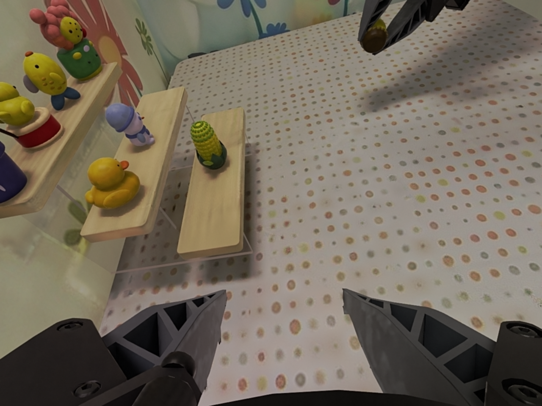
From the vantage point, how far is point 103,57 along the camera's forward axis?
1.233ft

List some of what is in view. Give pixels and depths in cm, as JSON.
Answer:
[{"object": "yellow chick figurine", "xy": [22, 128], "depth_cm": 21.6}, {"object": "corn cob figurine", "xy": [214, 155], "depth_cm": 27.9}, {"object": "yellow duck figurine", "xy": [120, 184], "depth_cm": 21.6}, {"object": "yellow fish figurine", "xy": [42, 79], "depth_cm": 24.4}, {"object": "colorful figurine", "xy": [60, 32], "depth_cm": 26.7}, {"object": "yellow brown figurine", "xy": [377, 34], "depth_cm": 31.5}]

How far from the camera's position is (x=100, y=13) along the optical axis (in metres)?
0.380

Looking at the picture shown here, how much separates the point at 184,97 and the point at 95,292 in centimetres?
22.7

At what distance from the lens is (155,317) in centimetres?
8.2

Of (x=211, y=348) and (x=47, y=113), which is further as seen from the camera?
(x=47, y=113)

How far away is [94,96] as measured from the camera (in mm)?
273

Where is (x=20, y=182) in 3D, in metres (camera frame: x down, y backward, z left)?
(-0.013, -0.197, 0.168)

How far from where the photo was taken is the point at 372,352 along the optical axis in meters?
0.089

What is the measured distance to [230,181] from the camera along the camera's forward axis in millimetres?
284

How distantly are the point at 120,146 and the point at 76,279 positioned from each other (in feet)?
0.430

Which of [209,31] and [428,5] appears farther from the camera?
[209,31]

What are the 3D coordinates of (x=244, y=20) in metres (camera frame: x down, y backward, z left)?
(-0.391, -0.630, 0.057)

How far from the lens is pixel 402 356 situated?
0.071m

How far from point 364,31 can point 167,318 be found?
349 mm

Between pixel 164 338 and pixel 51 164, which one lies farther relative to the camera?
pixel 51 164

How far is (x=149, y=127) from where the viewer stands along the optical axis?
0.983 ft
